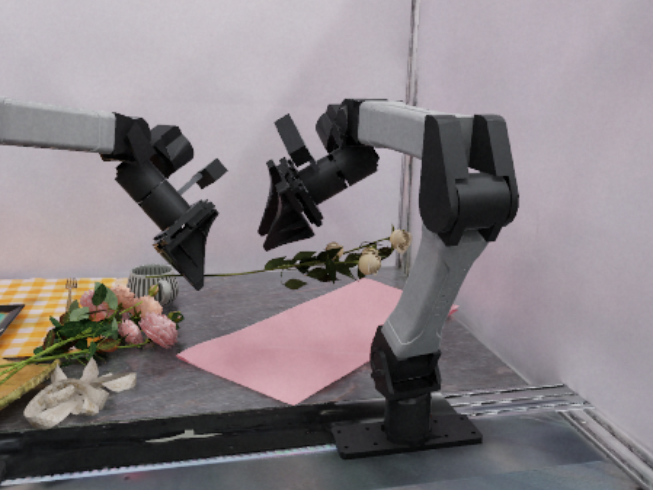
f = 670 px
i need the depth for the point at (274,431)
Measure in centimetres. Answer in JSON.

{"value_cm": 93.2}

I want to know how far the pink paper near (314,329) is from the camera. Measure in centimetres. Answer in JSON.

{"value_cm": 129.2}

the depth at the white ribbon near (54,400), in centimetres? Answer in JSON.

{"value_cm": 98.2}

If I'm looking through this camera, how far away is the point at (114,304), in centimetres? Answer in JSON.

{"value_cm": 119.8}

